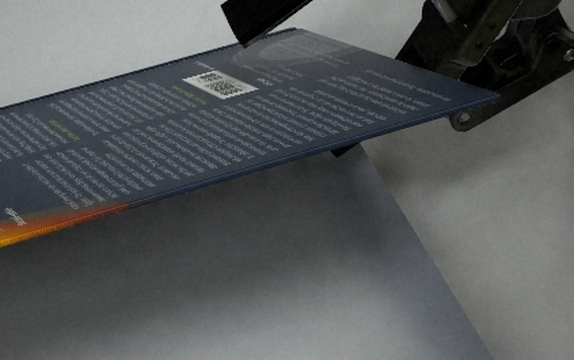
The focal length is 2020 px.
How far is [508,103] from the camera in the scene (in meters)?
0.79

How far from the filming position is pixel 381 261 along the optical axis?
30.00 inches

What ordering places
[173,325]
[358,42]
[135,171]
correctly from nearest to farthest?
[135,171]
[173,325]
[358,42]

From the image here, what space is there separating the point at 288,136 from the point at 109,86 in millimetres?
164

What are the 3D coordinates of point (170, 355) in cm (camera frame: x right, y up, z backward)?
(-4.2, -6.3, -73.1)

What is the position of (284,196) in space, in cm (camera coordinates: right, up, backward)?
(-0.1, -0.6, -78.6)

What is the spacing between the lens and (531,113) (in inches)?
34.54

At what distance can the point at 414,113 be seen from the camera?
2.159ft

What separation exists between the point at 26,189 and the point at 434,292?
0.17 meters

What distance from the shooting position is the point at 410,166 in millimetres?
855

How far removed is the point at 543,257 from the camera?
82.0 centimetres

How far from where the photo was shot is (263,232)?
772 millimetres

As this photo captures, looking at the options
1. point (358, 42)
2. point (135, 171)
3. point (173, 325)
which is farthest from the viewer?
point (358, 42)

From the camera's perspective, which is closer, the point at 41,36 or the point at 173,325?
the point at 173,325

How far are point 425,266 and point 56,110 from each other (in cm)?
15.6

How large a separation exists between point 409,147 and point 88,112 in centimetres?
15.9

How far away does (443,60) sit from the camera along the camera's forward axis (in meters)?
0.77

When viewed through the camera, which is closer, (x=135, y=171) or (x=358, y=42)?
(x=135, y=171)

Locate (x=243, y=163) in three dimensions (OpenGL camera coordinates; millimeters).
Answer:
(-14, 5, -642)

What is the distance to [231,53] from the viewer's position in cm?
82.1

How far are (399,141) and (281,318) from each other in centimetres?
14.8

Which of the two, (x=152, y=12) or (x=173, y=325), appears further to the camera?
(x=152, y=12)

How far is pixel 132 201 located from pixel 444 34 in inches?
7.49
